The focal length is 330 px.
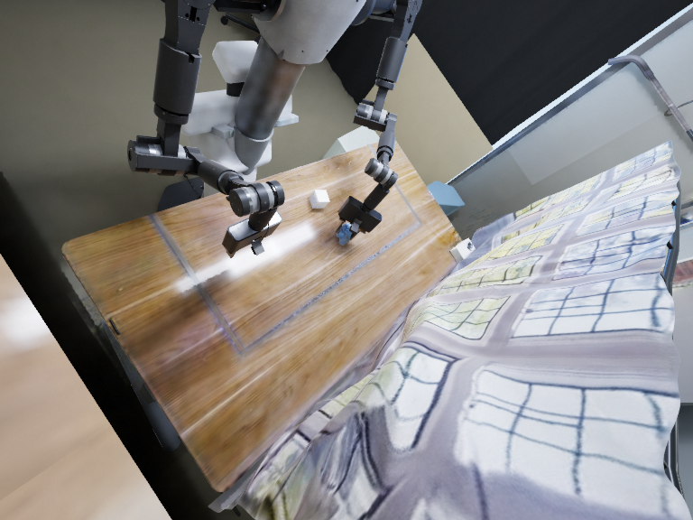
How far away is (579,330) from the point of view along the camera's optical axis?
52.9 cm

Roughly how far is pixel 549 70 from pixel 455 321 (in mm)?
2160

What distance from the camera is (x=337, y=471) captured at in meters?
0.526

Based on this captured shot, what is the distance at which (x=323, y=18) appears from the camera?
88.3cm

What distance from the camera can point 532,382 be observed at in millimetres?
489

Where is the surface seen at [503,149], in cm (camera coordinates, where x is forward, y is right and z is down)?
(250.5, 120.8, -84.8)

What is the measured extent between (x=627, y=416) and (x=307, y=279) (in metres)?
0.904

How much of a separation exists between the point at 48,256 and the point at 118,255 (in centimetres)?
97.8

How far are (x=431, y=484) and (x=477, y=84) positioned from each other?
2.666m

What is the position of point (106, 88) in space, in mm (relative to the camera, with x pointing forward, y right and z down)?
(1920, -1414, -1011)

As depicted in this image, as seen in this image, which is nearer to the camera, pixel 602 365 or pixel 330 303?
pixel 602 365

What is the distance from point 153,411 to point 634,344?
66.90 inches

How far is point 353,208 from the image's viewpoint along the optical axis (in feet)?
3.798

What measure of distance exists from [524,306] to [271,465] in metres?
0.648

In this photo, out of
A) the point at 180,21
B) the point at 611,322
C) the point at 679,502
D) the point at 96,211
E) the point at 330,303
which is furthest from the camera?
the point at 96,211

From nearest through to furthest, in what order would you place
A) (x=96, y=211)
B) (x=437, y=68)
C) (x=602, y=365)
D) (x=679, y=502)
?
(x=679, y=502), (x=602, y=365), (x=96, y=211), (x=437, y=68)

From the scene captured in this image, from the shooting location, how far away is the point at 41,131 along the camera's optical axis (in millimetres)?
1658

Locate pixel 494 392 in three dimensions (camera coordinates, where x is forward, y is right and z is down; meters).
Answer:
(0.500, 0.227, 0.202)

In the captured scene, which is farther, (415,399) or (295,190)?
(295,190)

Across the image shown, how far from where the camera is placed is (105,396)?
4.631 ft

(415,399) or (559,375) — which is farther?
(415,399)

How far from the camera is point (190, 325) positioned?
35.17 inches

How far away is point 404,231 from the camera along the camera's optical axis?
1509 mm
